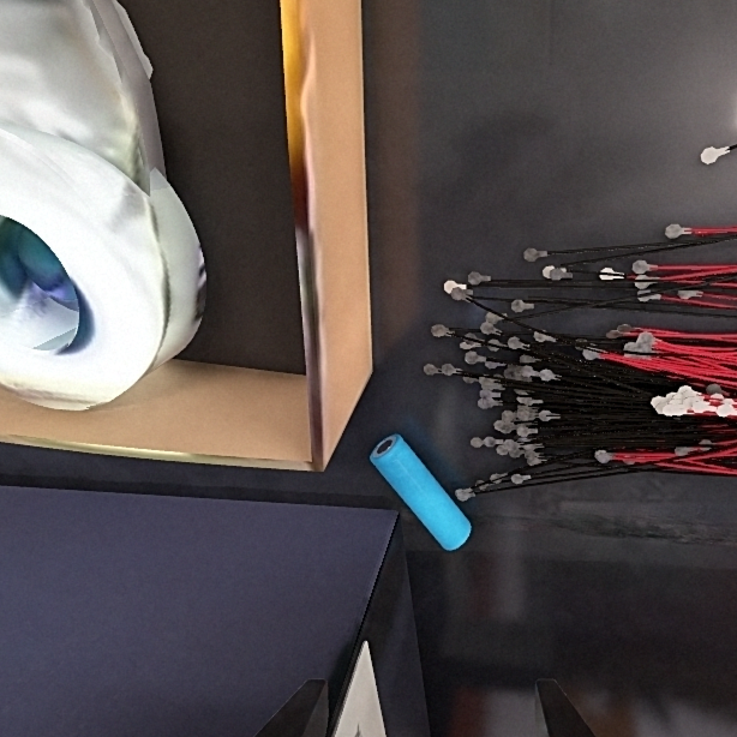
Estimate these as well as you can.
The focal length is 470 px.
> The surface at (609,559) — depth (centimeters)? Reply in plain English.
The distance between the lens and the surface at (609,559) is 18.9 centimetres.
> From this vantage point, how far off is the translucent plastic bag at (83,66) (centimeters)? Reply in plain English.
The distance from the camera to the translucent plastic bag at (83,66) is 11.7 centimetres.
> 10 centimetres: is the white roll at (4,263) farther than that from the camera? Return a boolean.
True
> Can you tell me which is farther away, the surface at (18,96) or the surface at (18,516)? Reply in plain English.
In terms of distance to the camera, between the surface at (18,96) and the surface at (18,516) the larger belongs to the surface at (18,516).
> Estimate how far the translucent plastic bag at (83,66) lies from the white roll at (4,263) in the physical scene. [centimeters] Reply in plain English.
The white roll at (4,263) and the translucent plastic bag at (83,66) sit about 6.6 centimetres from each other.
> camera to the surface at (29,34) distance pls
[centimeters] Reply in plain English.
Relative to the camera, the surface at (29,34) sits at a depth of 11.3 centimetres.
